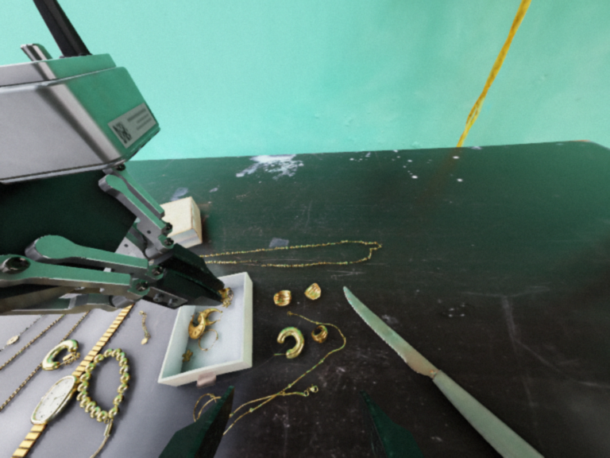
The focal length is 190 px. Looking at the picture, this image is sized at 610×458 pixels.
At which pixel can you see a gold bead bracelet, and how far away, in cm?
(113, 412), 14.6 cm

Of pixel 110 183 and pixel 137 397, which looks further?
pixel 137 397

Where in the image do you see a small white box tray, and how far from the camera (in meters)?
(239, 330), 0.187 meters

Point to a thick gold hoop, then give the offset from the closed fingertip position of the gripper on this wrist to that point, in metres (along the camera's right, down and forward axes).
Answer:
[55, 365], offset (-0.222, 0.025, 0.054)

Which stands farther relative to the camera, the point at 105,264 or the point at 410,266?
the point at 410,266

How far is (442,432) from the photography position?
133 millimetres

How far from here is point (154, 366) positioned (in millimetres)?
172

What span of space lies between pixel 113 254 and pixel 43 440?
185mm

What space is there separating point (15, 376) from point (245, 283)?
8.61 inches

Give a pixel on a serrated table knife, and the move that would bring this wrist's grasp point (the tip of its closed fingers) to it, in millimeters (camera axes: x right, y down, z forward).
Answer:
(496,438), offset (131, 38, 6)

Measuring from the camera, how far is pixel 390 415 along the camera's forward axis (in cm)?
14.0

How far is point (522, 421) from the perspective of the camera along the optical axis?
0.440 feet

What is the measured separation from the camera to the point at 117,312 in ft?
0.69

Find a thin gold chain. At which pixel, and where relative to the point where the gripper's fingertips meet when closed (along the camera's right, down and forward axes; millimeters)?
[312, 387], offset (11, 28, 34)

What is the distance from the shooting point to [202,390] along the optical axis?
0.517ft

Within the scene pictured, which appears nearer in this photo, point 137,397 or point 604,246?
point 137,397

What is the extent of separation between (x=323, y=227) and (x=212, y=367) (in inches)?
8.03

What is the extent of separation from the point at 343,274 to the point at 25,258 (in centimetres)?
22.0

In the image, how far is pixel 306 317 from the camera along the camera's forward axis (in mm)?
194

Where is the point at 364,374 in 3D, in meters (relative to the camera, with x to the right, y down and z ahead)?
(0.050, 0.121, 0.158)

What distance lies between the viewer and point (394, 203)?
1.030 ft

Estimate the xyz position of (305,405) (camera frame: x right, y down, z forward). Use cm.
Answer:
(0.0, 13.7, 14.7)
